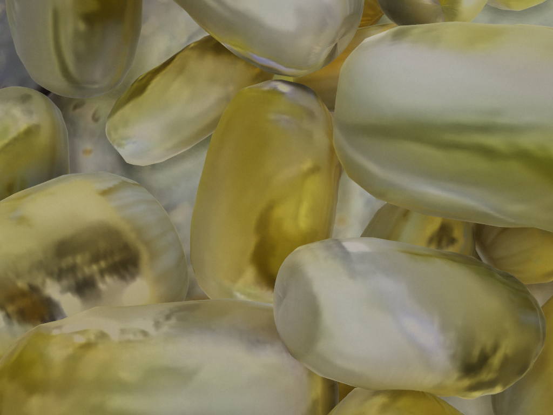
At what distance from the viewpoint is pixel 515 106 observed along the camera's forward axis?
0.720 feet

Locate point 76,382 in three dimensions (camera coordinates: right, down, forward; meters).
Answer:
(-0.071, 0.063, 0.218)

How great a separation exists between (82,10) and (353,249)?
208 mm

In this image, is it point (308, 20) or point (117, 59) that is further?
point (117, 59)

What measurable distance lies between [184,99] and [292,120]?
7.6 cm

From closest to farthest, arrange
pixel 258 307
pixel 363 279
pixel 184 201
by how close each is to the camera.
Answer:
pixel 363 279 < pixel 258 307 < pixel 184 201

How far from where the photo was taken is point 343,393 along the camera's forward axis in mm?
274

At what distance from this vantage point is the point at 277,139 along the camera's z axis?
29.2 centimetres

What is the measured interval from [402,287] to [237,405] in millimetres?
75

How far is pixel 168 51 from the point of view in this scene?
1.330 ft

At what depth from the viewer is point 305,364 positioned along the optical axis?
229 mm

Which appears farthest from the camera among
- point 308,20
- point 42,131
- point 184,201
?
point 184,201

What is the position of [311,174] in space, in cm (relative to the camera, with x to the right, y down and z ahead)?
(1.7, -1.6, 29.2)

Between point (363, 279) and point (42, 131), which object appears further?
point (42, 131)

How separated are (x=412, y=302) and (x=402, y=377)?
2.9 cm

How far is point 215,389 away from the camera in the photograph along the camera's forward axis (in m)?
0.226

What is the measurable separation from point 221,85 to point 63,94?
0.103 meters

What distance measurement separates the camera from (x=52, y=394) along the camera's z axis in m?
0.216

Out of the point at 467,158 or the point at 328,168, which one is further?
the point at 328,168

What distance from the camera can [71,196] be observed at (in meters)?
0.287

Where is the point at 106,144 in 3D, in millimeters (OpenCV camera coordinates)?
(-109, -41, 393)

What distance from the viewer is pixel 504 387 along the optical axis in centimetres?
23.9

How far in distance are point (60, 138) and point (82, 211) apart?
0.092m
